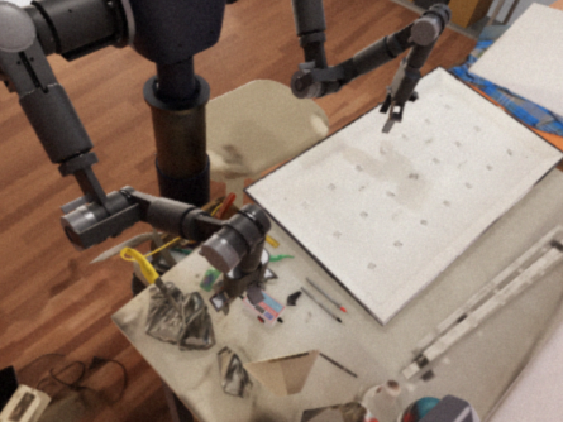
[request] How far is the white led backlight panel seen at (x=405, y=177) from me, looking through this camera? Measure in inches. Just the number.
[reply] 54.0
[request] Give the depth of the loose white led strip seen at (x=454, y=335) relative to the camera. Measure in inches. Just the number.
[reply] 42.2
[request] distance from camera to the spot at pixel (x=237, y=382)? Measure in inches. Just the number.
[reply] 36.1
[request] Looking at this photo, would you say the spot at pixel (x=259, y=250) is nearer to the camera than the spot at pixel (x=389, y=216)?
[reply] Yes
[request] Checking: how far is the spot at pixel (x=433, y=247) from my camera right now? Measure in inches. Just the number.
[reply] 48.6
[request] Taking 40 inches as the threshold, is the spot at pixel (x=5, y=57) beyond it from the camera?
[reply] No
